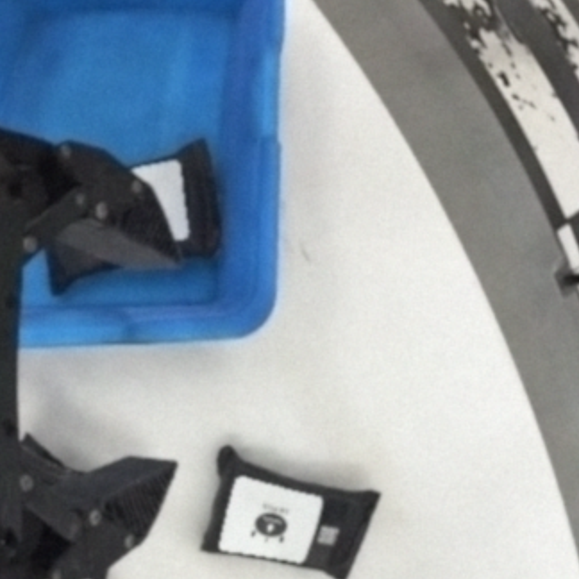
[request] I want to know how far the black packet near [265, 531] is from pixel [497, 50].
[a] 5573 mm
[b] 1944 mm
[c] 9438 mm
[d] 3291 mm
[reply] b
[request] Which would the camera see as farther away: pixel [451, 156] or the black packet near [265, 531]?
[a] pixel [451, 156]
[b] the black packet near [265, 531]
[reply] a
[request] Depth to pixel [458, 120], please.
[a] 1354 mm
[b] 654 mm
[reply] a
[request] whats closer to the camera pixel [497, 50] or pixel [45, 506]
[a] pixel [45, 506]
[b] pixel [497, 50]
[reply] a
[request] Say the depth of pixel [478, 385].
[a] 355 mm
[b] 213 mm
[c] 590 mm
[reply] a
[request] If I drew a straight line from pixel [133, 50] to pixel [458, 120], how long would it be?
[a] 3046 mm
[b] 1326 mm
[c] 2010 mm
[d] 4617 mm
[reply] b
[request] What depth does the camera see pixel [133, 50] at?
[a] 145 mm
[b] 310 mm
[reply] b
